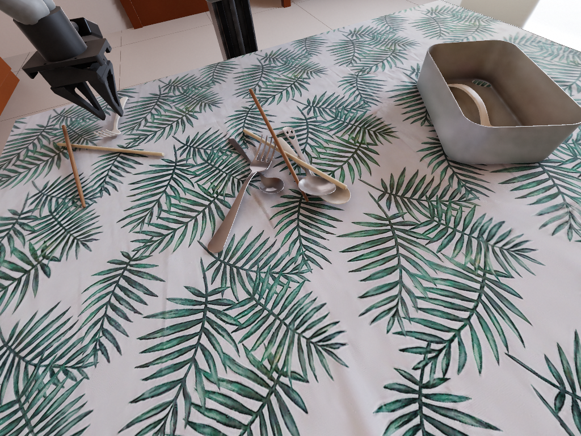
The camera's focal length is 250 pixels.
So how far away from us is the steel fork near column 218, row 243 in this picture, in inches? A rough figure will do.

11

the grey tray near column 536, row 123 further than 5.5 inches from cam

Yes.

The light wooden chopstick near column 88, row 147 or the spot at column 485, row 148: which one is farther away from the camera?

light wooden chopstick near column 88, row 147

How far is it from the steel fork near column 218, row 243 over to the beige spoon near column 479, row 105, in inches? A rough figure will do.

16

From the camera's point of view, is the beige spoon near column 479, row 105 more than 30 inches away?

No.

